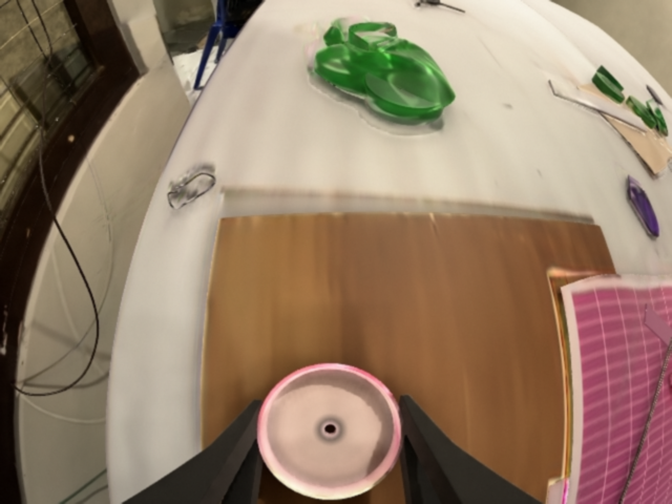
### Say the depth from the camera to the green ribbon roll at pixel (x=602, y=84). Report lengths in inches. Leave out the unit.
11.3

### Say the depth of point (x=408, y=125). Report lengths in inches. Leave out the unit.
8.5

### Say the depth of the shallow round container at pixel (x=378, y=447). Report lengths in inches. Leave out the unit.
3.7

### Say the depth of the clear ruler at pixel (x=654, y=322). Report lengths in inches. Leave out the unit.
5.2

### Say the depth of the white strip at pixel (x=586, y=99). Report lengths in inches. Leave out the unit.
10.4

